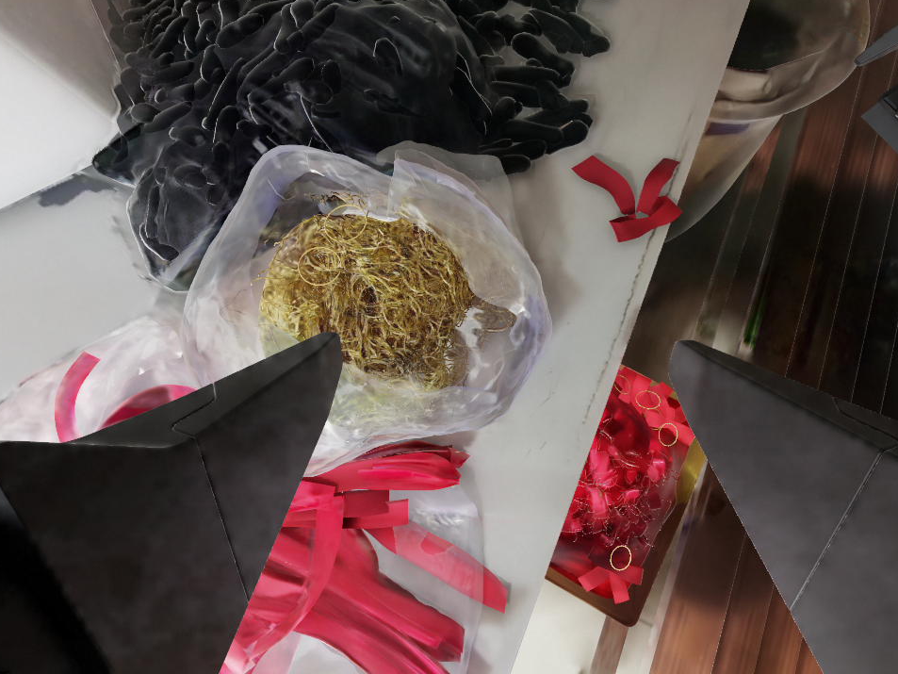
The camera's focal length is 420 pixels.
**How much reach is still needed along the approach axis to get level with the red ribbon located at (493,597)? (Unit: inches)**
Approximately 3.5 inches

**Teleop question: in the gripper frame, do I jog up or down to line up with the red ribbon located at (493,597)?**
Down

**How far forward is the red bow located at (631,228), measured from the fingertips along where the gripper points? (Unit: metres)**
Approximately 0.252 metres

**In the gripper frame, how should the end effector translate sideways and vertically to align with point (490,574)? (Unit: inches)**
Right by 0.2 inches, down by 9.6 inches

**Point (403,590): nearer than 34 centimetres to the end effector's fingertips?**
Yes

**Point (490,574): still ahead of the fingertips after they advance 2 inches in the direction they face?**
Yes

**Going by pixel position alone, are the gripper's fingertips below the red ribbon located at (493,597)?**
No

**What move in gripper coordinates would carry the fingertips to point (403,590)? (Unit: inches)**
Left by 2.2 inches, down by 9.9 inches, forward by 3.6 inches

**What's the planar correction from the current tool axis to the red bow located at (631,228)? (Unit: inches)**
Right by 5.0 inches, down by 1.1 inches

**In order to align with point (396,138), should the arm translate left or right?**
Left

